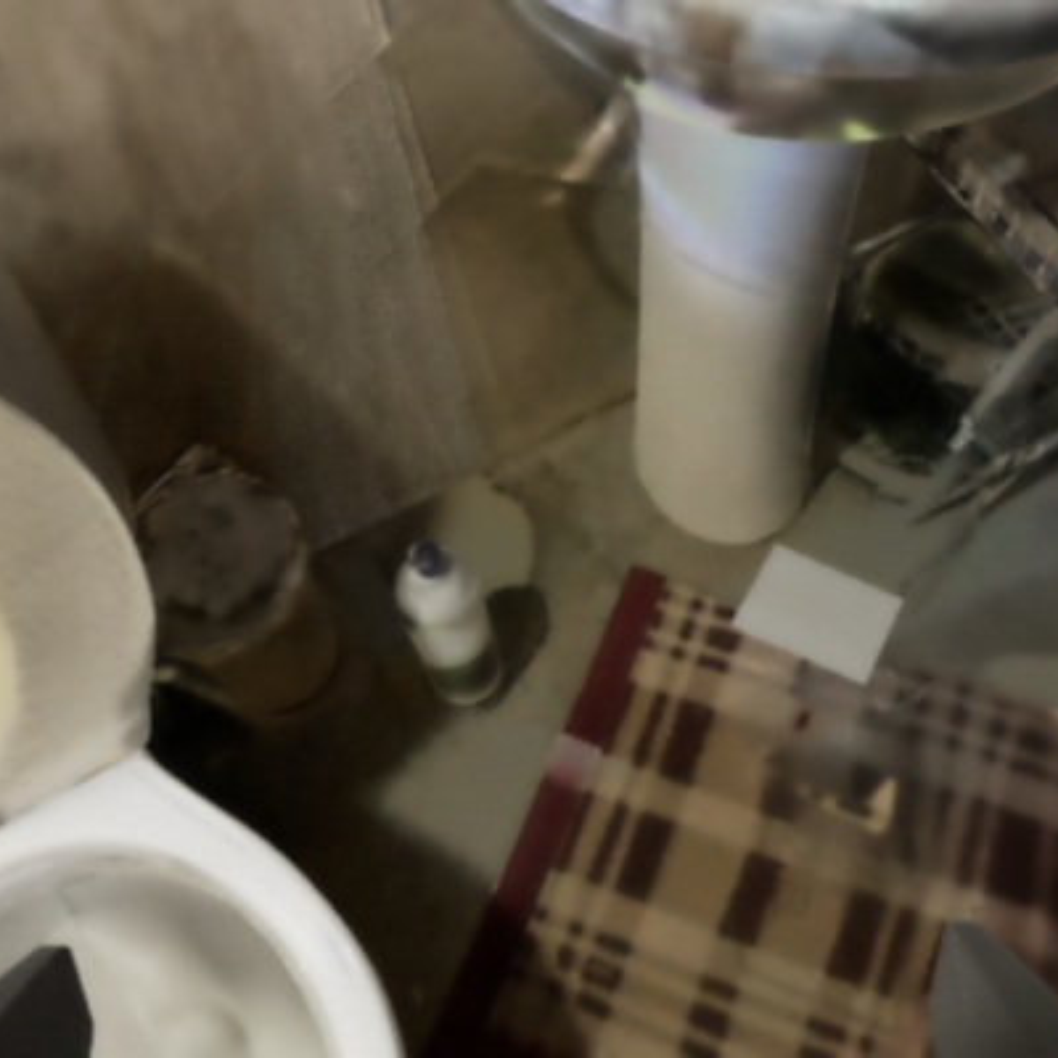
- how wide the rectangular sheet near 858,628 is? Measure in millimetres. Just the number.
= 148
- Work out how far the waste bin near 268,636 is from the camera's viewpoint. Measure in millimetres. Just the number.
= 1033
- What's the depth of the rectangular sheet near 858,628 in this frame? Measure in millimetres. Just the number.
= 1237
